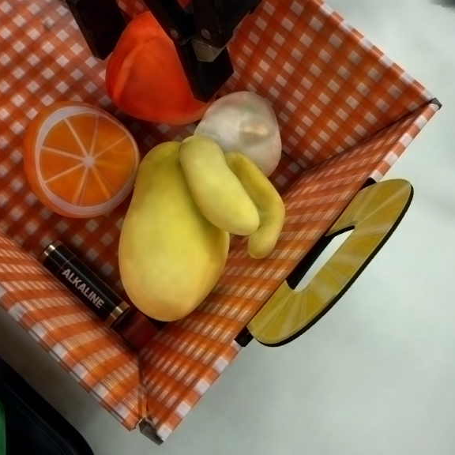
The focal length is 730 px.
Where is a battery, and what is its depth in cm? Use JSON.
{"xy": [56, 251], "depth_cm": 34.8}
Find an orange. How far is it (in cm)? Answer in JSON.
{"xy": [91, 159], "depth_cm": 33.0}
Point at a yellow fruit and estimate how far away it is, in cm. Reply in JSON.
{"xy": [161, 278], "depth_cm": 29.1}
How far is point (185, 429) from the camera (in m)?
0.35
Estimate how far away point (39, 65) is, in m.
0.38
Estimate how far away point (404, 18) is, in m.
0.51
